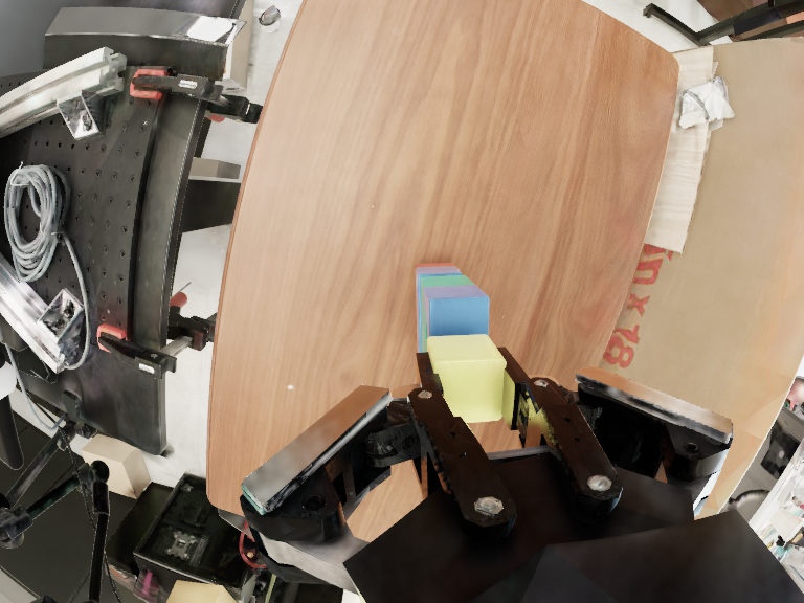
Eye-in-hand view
Input: Is the crumpled tape located at x=697, y=98 sitting left or right of the fingertips?
A: right
B: left
Output: A
Input: Vertically, in the tool's frame, how far is it from the tool tip's line to the coiled grey cable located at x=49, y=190?
A: down 0.117m
B: up 0.117m
Output: B
Input: right of the claw: the coiled grey cable?
A: Yes
B: No
Output: B
Input: What's the distance to the crumpled tape located at x=697, y=98 from the camera position?
A: 0.433m
B: 0.239m
C: 0.132m
D: 0.073m
Output: B
